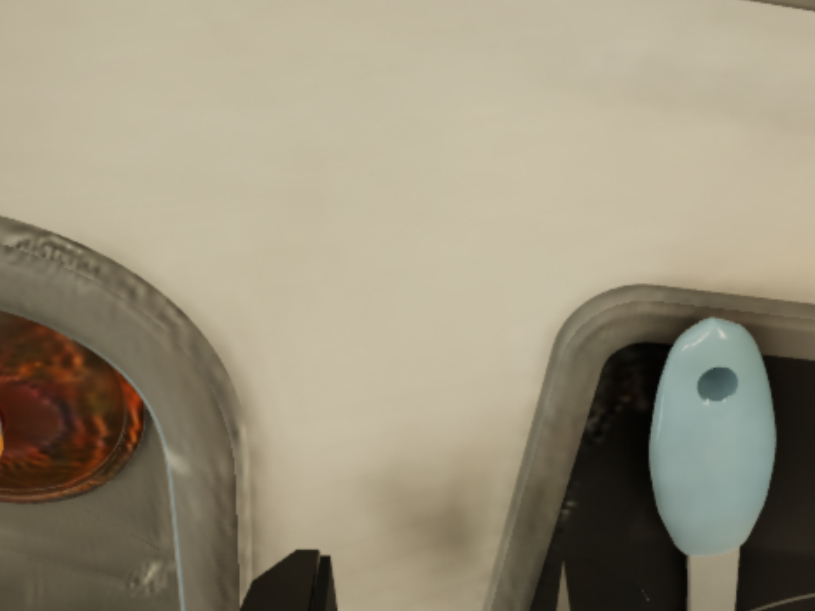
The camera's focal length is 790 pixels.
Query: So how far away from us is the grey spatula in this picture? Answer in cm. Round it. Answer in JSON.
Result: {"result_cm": 12}
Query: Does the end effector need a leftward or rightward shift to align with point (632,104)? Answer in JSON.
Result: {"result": "right"}
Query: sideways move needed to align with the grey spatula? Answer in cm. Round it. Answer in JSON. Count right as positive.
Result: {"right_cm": 4}
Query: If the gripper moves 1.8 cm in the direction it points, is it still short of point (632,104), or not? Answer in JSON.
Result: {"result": true}
